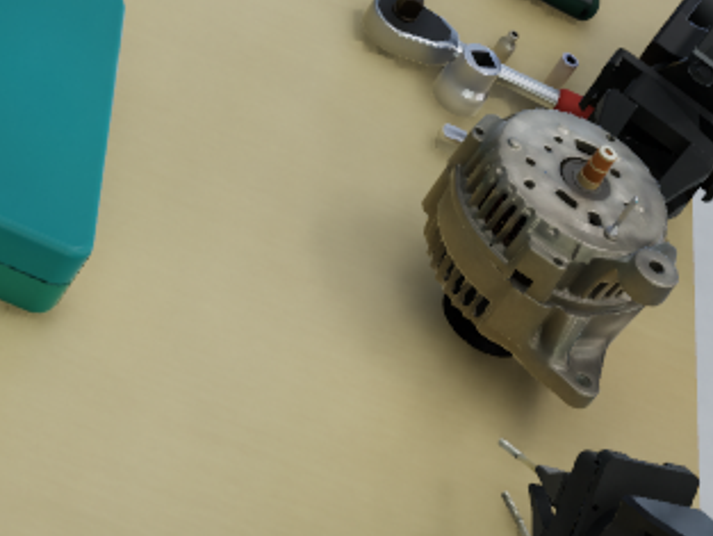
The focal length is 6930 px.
Question: What depth does the camera see the alternator housing at x=559, y=252 at? A rough figure will do.
Answer: About 13 ft

Question: Please report the distance between the lens and the silver socket at x=470, y=69. A rough figure will do.
Answer: About 14 ft

Question: Depth estimate for the point at x=449, y=423, please. A rough figure will do.
Answer: About 13 ft

